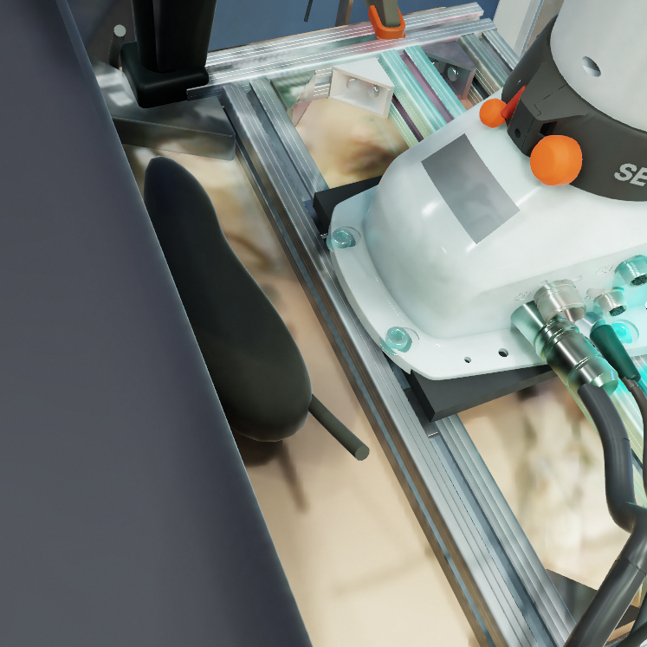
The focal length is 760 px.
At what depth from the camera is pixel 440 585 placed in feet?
1.374

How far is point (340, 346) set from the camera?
0.478 metres

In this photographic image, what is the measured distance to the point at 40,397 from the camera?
8.95 inches

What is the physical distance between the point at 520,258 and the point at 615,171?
6.1cm

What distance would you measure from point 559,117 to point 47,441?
276 mm

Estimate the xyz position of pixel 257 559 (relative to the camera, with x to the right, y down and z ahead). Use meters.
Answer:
(-0.018, 0.066, 0.216)

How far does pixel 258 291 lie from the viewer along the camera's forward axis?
401mm

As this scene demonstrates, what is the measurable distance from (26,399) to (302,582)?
0.758 feet

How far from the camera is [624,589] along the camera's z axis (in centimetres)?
31.6

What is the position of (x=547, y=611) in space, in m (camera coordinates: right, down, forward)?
(0.110, 0.141, 0.382)

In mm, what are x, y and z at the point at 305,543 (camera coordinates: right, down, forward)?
(-10, 120, 423)

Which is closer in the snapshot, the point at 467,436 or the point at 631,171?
the point at 631,171

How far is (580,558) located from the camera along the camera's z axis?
435mm

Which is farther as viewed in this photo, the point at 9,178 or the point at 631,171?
the point at 631,171

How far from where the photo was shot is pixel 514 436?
472 mm

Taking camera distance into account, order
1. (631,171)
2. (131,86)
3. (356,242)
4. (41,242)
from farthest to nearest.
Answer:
(131,86)
(356,242)
(631,171)
(41,242)

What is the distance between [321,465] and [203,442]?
0.226 metres

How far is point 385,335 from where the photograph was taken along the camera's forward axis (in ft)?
1.435

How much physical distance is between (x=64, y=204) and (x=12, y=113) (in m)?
0.052

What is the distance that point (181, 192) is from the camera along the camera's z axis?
433 mm

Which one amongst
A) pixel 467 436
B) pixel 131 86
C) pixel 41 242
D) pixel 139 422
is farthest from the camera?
pixel 131 86

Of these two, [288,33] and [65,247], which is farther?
[288,33]

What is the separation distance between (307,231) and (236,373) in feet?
0.476
